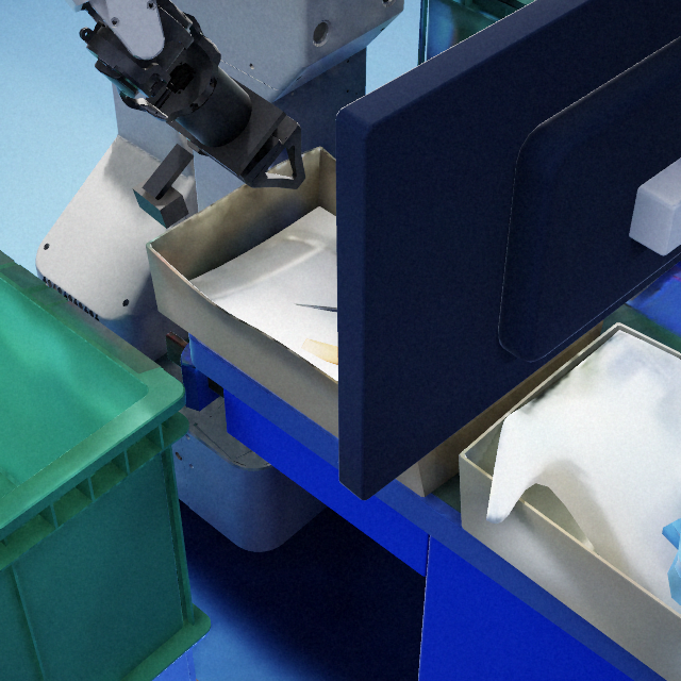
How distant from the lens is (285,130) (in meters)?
1.139

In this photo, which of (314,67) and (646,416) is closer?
(646,416)

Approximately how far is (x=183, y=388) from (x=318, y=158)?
0.290m

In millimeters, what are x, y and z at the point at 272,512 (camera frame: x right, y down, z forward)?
(-97, 247, 1921)

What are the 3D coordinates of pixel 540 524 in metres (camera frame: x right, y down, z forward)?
(0.153, 0.141, 1.026)

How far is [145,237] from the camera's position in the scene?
1933 mm

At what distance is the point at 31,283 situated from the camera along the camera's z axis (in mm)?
1380

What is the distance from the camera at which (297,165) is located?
118.1 cm

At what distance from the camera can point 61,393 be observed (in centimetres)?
143.6

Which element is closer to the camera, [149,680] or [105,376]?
[105,376]

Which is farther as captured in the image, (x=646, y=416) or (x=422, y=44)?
(x=422, y=44)

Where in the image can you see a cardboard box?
(193, 241)

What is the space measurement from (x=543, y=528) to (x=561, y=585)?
64mm

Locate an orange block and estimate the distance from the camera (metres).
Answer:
[319,350], 1.255 metres

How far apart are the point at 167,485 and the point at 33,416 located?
238 mm

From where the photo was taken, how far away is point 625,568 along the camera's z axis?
1.024 metres

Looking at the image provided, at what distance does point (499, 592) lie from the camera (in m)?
1.167

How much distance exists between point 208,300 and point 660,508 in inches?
17.06

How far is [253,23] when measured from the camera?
5.127 ft
